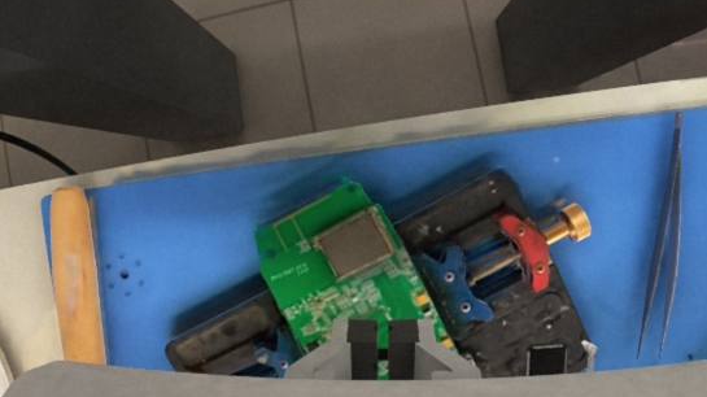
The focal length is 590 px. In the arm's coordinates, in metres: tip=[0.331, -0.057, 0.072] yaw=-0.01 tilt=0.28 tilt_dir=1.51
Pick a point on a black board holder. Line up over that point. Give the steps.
Black board holder: at (459, 226)
Going straight down, the gripper lands at: (382, 313)
Offset right in the picture: about 0.031 m
Offset up in the picture: about 0.033 m
Picture right, in the arm's axes = (cos(yaw), sin(yaw)) = (cos(-0.01), sin(-0.01)) = (1.000, -0.010)
Picture up, in the arm's axes = (-sin(yaw), cos(yaw)) = (0.010, 1.000)
Move = offset right * picture right + offset up * picture up = 0.031 * (1.000, -0.010) + 0.033 * (0.010, 1.000) = (0.031, 0.033) m
New position = tip + move = (0.331, -0.057) + (0.031, 0.033) = (0.362, -0.024) m
Distance to move = sqrt(0.031^2 + 0.033^2) = 0.045 m
Lined up to begin with (within 0.02 m)? 0.045 >= 0.02, so no
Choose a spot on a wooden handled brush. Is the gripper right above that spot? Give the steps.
Wooden handled brush: at (77, 236)
Going straight down, the gripper lands at: (382, 313)
Offset right in the picture: about -0.128 m
Offset up in the picture: about 0.029 m
Picture right, in the arm's axes = (cos(yaw), sin(yaw)) = (cos(-0.01), sin(-0.01)) = (1.000, -0.010)
Picture up, in the arm's axes = (-sin(yaw), cos(yaw)) = (0.010, 1.000)
Move = offset right * picture right + offset up * picture up = -0.128 * (1.000, -0.010) + 0.029 * (0.010, 1.000) = (-0.128, 0.030) m
New position = tip + move = (0.331, -0.057) + (-0.128, 0.030) = (0.203, -0.027) m
Distance to move = sqrt((-0.128)^2 + 0.030^2) = 0.131 m
Lined up (within 0.02 m)? 0.131 >= 0.02, so no
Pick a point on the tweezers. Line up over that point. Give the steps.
Tweezers: at (672, 264)
Going straight down, the gripper lands at: (382, 313)
Offset right in the picture: about 0.128 m
Offset up in the picture: about 0.014 m
Picture right, in the arm's axes = (cos(yaw), sin(yaw)) = (cos(-0.01), sin(-0.01)) = (1.000, -0.010)
Picture up, in the arm's axes = (-sin(yaw), cos(yaw)) = (0.010, 1.000)
Move = offset right * picture right + offset up * picture up = 0.128 * (1.000, -0.010) + 0.014 * (0.010, 1.000) = (0.128, 0.013) m
New position = tip + move = (0.331, -0.057) + (0.128, 0.013) = (0.459, -0.044) m
Distance to move = sqrt(0.128^2 + 0.013^2) = 0.129 m
Lined up to begin with (within 0.02 m)? 0.129 >= 0.02, so no
